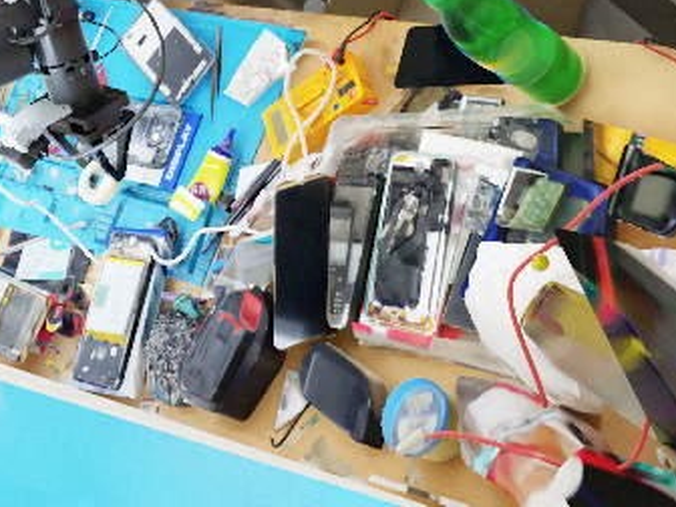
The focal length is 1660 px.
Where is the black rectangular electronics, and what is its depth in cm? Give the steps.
Position in the image: (363, 401)
Endpoints: (329, 418), (369, 370)
Size in pixels = √((369 − 329)² + (418 − 370)²) = 62 px
True size ≈ 5.9 cm
Distance from the camera = focal length × true size / size in pixels = 1660 × 5.9 / 62 = 158.0 cm
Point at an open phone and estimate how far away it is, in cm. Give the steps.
Position in the image: (429, 256)
Endpoints: (400, 329), (433, 155)
Size in pixels = √((433 − 400)² + (329 − 155)²) = 177 px
True size ≈ 17.4 cm
Distance from the camera = focal length × true size / size in pixels = 1660 × 17.4 / 177 = 163.2 cm
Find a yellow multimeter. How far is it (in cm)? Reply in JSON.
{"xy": [341, 103], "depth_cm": 176.6}
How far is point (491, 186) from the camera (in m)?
1.601
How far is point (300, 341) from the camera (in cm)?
165.4
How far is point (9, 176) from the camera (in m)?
2.068
